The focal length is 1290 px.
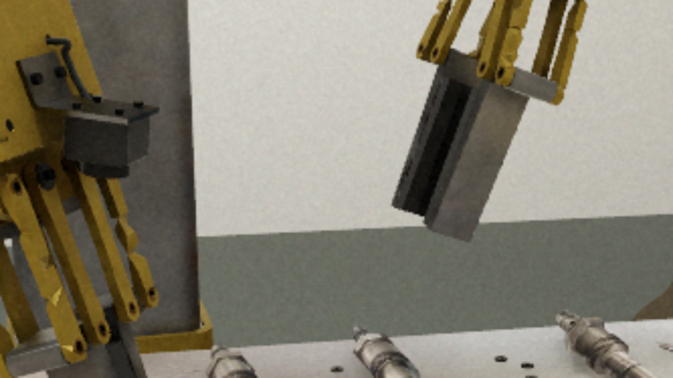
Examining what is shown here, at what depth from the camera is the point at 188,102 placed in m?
1.004

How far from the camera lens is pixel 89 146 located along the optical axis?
455 millimetres

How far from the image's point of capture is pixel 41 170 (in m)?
0.457

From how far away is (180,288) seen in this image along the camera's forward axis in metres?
1.027

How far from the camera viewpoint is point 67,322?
1.470 ft

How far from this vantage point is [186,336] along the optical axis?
40.44 inches

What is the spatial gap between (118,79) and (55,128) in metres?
0.522

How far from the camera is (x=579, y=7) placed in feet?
1.860

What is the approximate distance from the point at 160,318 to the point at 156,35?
224mm

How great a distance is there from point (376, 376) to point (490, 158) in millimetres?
132

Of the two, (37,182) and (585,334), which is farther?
(585,334)

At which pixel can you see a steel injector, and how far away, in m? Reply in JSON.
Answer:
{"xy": [393, 372], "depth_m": 0.634}

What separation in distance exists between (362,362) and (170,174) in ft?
1.247

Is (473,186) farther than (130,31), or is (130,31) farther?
(130,31)

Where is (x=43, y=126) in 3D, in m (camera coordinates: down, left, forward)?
(-0.022, 0.103, 0.460)

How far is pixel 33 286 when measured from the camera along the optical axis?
3.280ft

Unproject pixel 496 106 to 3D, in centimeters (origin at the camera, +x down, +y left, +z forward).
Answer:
(-3.7, -7.2, 57.7)

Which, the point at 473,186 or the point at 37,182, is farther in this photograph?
the point at 473,186
